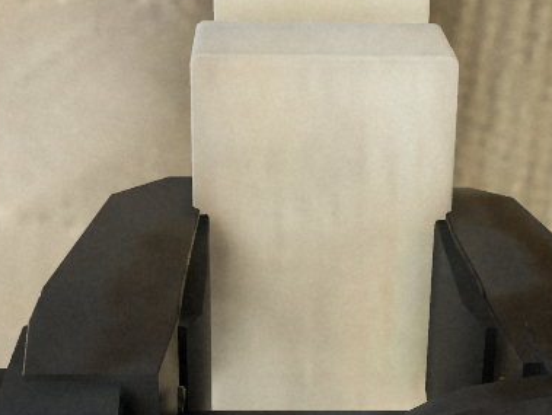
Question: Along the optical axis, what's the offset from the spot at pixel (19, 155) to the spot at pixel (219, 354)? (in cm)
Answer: Depth difference is -4cm.

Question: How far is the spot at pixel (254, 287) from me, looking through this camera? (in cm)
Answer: That's 15cm.

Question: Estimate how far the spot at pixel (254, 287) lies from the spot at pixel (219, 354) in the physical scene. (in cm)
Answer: Just about 1cm.

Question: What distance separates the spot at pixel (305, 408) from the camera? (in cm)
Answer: Roughly 15cm from the viewpoint.

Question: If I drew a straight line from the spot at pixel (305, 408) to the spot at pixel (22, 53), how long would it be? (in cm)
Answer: Around 7cm.

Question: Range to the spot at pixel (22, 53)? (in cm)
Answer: 19cm, roughly.

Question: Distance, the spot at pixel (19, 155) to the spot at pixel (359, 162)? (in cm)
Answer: Close to 7cm.

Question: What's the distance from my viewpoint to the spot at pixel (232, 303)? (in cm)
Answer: 15cm or so.

